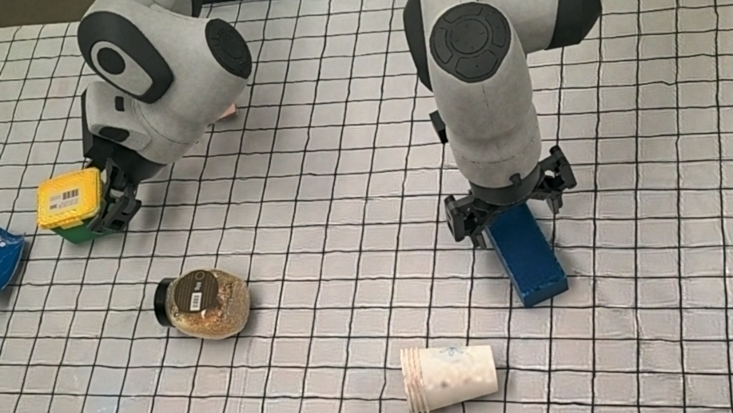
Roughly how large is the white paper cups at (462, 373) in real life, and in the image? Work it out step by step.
Actual size ≈ 8.0 cm
Opposite edges: (420, 380), (494, 368)
Size in pixels = √((494 − 420)² + (380 − 368)²) = 75 px
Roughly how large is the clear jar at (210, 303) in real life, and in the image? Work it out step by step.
Actual size ≈ 9.8 cm
Opposite edges: (165, 303), (249, 303)
Size in pixels = 249 − 165 = 84 px
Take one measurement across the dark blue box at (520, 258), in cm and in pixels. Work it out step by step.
Actual size ≈ 6.1 cm
Opposite edges: (503, 267), (548, 244)
Size in pixels = √((548 − 503)² + (267 − 244)²) = 51 px
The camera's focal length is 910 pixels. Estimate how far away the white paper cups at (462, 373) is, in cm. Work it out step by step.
Depth = focal length × actual size ÷ size in pixels = 910 × 8.0 ÷ 75 = 97.1 cm
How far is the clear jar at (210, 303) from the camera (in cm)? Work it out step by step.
Depth = focal length × actual size ÷ size in pixels = 910 × 9.8 ÷ 84 = 106.2 cm
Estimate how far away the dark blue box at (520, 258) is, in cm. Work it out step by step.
Depth = focal length × actual size ÷ size in pixels = 910 × 6.1 ÷ 51 = 108.8 cm
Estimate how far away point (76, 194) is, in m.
1.174
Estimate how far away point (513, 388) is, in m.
1.009
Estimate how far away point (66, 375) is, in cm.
114.5
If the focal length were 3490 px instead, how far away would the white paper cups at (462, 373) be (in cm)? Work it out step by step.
Depth = focal length × actual size ÷ size in pixels = 3490 × 8.0 ÷ 75 = 372.3 cm
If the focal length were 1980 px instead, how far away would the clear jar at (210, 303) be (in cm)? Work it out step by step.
Depth = focal length × actual size ÷ size in pixels = 1980 × 9.8 ÷ 84 = 231.0 cm
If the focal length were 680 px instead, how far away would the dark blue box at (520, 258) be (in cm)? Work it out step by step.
Depth = focal length × actual size ÷ size in pixels = 680 × 6.1 ÷ 51 = 81.3 cm
